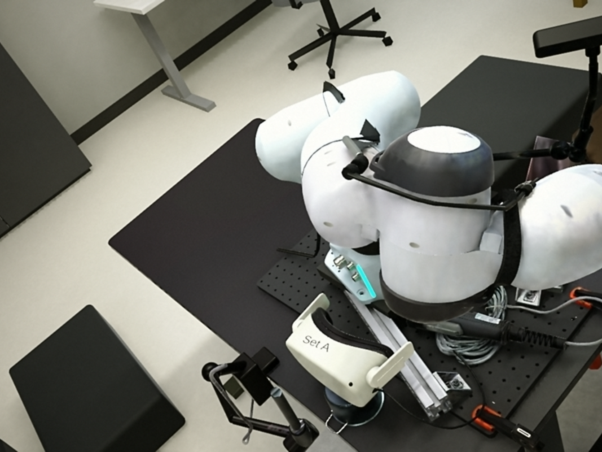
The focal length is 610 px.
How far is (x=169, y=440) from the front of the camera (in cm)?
202.6

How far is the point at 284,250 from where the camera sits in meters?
1.35

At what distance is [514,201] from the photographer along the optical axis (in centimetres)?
58.7

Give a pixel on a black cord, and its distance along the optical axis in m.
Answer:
(472, 420), 0.895 m

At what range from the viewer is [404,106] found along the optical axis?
86.3cm

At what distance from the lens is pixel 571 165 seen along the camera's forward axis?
1.59 meters

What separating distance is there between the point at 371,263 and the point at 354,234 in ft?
1.26

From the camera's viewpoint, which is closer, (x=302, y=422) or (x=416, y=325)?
(x=302, y=422)

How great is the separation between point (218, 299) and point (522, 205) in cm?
88.0

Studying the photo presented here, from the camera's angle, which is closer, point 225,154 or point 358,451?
point 358,451

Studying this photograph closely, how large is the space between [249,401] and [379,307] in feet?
3.55

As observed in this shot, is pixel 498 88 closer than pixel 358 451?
No

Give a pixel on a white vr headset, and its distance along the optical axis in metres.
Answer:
(349, 373), 0.904 metres

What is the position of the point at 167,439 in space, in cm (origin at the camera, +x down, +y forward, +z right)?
(71.0, 201.1, -44.6)

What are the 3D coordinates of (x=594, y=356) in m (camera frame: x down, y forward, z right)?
(0.202, 0.957, 0.454)

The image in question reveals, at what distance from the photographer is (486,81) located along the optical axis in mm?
2411

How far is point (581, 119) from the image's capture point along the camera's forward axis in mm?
1089

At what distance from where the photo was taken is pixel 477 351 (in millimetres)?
1001

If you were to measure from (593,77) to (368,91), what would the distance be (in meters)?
0.41
